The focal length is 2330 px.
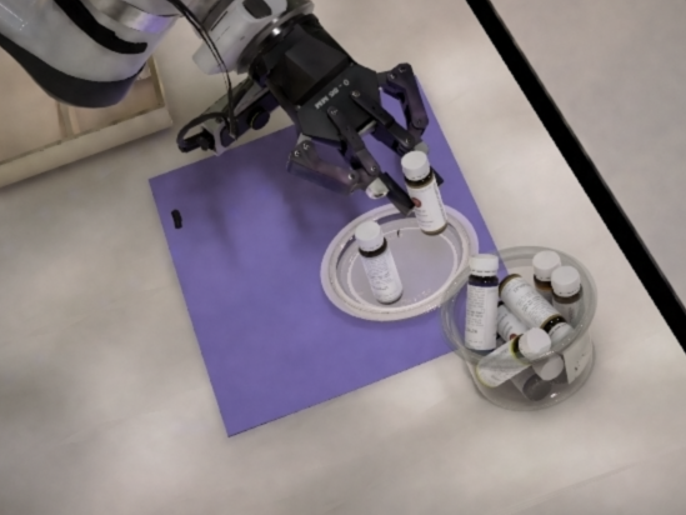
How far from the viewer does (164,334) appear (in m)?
1.95

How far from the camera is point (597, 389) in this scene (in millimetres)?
1791

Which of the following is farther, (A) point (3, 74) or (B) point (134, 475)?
(A) point (3, 74)

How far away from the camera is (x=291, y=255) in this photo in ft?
6.47

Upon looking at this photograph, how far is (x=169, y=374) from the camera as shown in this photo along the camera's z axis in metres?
1.92

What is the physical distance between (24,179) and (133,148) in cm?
10.4

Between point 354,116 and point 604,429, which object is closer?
point 604,429

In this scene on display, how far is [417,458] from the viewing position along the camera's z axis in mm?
1789

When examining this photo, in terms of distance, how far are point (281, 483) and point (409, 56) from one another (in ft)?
1.59

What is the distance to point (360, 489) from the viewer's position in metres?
1.78

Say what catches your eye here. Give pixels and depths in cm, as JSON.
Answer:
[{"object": "white bottle", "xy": [427, 191], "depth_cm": 187.3}]

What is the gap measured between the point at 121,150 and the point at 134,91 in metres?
0.08

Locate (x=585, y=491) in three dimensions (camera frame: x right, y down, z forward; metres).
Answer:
(0.180, 0.174, 1.727)

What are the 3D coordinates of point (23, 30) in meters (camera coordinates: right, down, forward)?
(-0.258, -0.183, 1.874)

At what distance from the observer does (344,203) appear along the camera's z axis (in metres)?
2.00

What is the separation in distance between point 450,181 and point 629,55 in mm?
203

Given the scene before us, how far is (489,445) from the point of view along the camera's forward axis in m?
1.78
